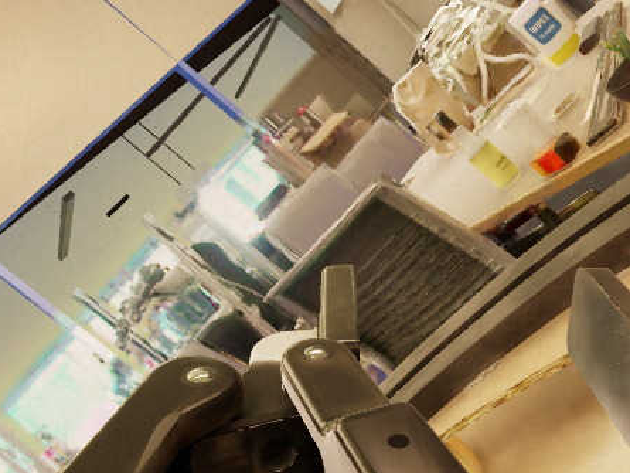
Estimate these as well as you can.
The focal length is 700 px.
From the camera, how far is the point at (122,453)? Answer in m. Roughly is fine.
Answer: 0.09 m
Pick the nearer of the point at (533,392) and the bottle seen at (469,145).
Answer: the point at (533,392)
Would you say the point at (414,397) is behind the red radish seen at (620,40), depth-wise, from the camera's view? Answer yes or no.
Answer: no
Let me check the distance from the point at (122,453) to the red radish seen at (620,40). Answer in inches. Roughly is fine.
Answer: 52 in
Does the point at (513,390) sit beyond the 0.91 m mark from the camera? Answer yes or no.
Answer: no
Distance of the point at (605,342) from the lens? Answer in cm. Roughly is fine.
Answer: 14 cm
